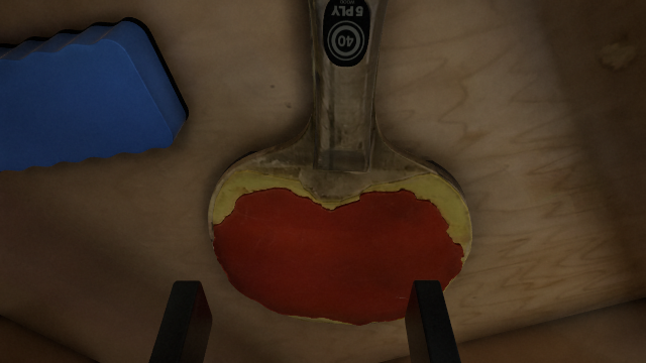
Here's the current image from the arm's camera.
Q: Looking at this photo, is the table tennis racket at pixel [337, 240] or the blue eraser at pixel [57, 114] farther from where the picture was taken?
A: It's the table tennis racket.
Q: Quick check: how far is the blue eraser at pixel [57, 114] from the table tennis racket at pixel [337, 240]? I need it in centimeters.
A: My estimate is 14.9cm.
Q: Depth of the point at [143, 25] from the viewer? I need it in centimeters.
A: About 17.0cm from the camera.
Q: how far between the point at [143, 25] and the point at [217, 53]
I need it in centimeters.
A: approx 3.1cm
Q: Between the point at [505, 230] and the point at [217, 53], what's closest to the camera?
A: The point at [217, 53], it seems.
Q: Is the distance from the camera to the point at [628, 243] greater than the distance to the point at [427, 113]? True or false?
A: True
